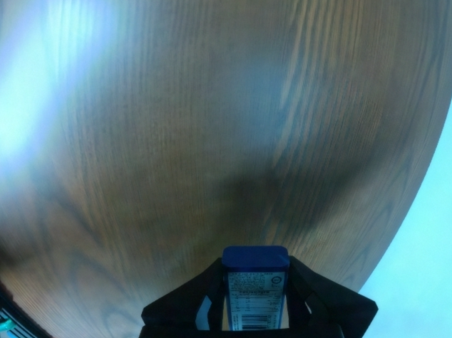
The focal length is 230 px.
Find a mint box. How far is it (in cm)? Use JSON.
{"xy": [266, 292], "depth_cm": 13.4}
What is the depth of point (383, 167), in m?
0.294
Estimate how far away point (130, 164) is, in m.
0.173
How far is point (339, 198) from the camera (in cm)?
29.4
